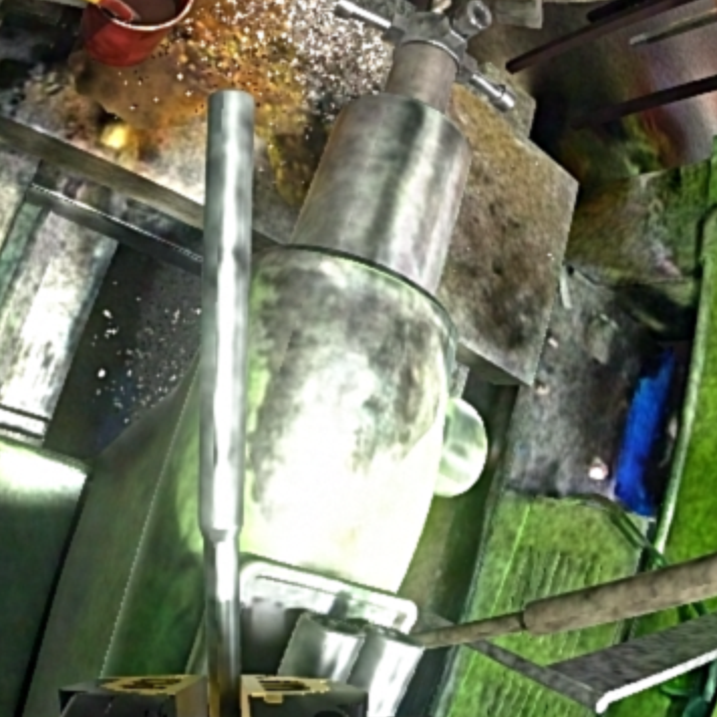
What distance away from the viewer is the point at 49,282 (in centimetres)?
44.3

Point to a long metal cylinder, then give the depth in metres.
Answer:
(232, 276), 0.174 metres

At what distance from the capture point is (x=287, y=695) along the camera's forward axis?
122 millimetres

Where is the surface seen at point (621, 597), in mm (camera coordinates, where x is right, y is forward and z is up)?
(124, 273, -104)

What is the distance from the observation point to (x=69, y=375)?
916mm

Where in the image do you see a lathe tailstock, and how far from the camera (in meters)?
(331, 452), 0.237 meters

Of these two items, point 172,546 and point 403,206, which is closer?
point 172,546

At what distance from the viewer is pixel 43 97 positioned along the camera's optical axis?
35.1 cm

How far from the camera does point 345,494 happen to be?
0.777 ft

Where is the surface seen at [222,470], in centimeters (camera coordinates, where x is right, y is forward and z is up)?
(-3.6, 17.1, -3.0)

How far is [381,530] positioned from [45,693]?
241 millimetres

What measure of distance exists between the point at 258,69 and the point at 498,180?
22.6cm

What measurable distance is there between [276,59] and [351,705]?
0.429m

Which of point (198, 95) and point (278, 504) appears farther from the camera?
point (198, 95)

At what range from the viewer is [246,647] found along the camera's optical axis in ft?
0.700

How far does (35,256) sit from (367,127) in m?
0.268

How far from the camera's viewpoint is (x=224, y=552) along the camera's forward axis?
0.563 feet

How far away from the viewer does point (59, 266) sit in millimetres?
448

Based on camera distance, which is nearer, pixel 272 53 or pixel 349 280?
pixel 349 280
